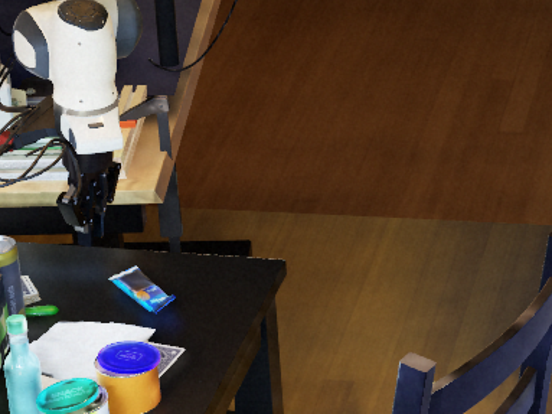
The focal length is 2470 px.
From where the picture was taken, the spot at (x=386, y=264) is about 5.24 meters away.
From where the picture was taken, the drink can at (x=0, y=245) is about 3.50 meters away.
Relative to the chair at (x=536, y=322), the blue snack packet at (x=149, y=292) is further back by 0.57 meters.
